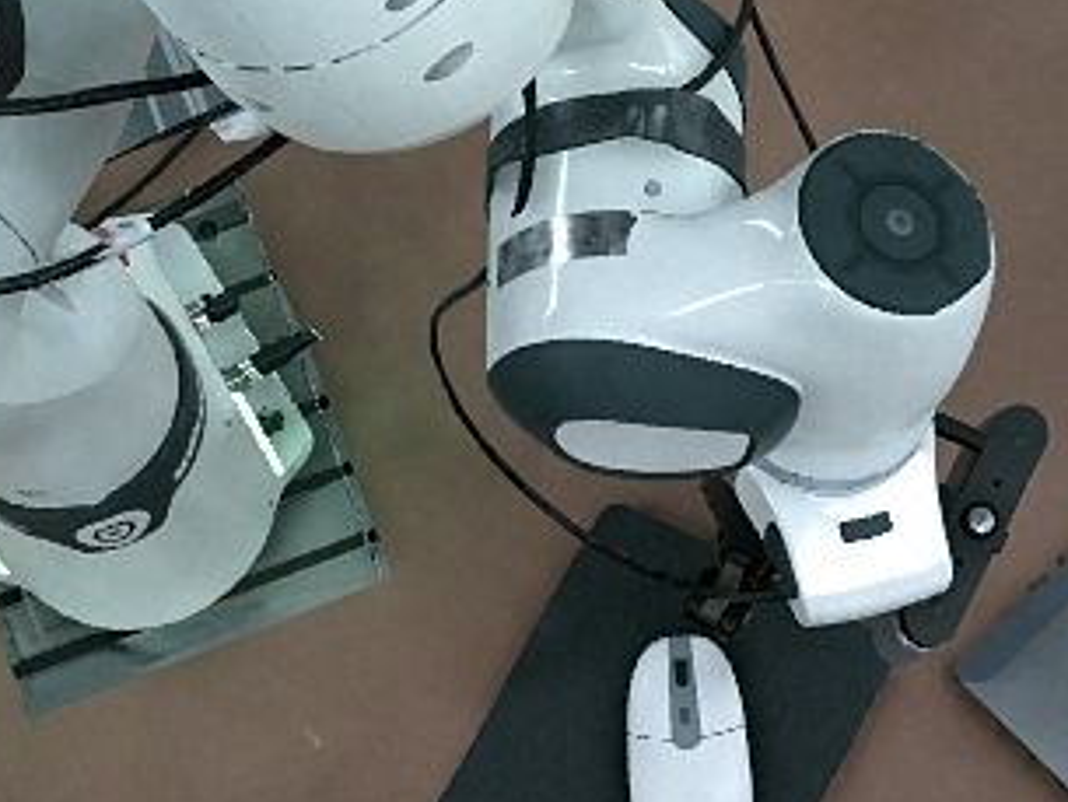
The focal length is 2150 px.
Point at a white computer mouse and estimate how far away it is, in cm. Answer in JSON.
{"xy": [698, 726], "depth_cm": 102.8}
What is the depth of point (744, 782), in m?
1.026
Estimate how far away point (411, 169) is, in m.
1.165
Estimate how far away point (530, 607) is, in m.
1.086
